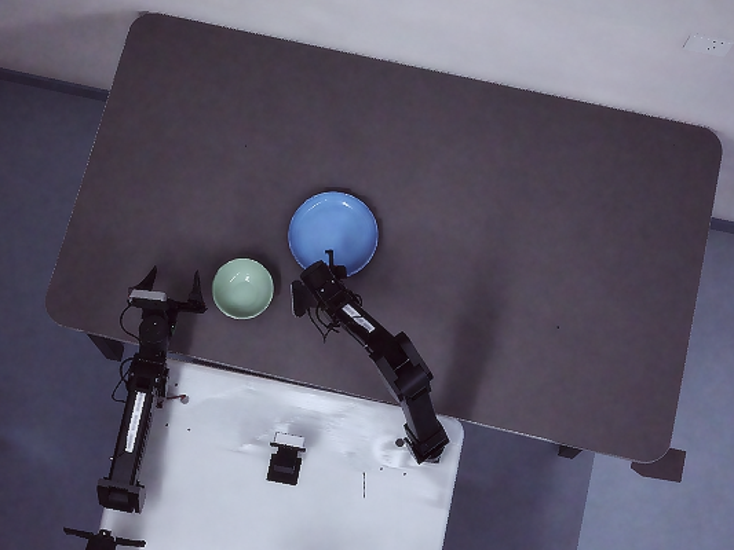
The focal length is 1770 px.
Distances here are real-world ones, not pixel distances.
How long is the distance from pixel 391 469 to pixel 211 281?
1.882ft

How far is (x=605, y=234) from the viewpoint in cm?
393.9

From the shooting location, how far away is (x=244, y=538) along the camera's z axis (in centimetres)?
377.9

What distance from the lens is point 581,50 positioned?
370.3cm

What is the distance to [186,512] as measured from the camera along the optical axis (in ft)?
12.437

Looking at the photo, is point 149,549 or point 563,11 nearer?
point 563,11

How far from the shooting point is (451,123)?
3.990 metres

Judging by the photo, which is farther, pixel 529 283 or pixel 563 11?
pixel 529 283

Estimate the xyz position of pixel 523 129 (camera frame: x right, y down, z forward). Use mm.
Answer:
(353, -327, 3988)

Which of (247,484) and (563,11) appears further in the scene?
(247,484)

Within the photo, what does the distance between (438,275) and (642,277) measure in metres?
0.451

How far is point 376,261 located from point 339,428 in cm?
37.9

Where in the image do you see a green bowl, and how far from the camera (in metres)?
[245, 288], 3.900 metres

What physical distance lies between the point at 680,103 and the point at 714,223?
0.833 meters

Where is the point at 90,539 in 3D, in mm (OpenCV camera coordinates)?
(-553, 529, 3544)

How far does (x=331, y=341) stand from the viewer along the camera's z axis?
388.2 centimetres

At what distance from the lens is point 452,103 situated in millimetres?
3999

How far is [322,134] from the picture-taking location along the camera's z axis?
13.061 ft
